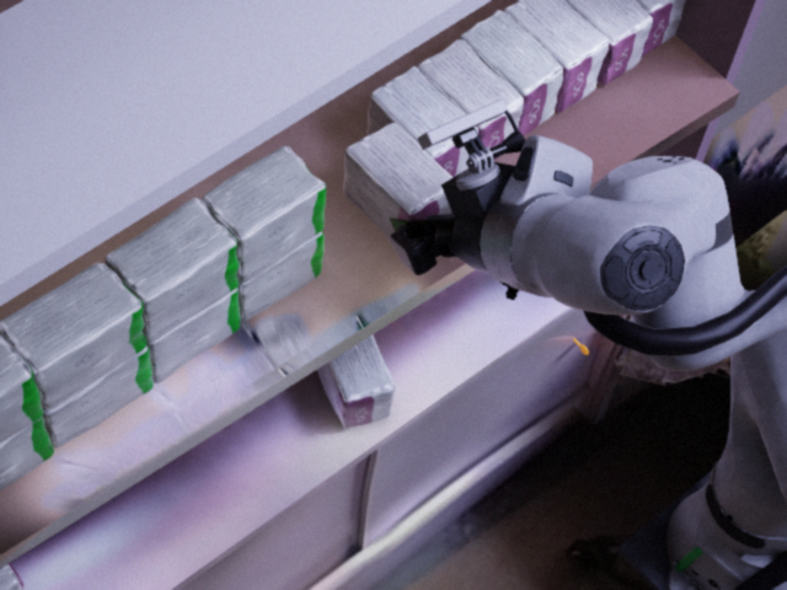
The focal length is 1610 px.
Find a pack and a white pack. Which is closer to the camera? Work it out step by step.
Pack: at (558, 32), depth ≈ 162.5 cm
White pack: at (269, 221), depth ≈ 140.2 cm
Comparison: 140.2 < 162.5
Answer: white pack
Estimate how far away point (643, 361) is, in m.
2.221
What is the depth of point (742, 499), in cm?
160.3
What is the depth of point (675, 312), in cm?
133.1
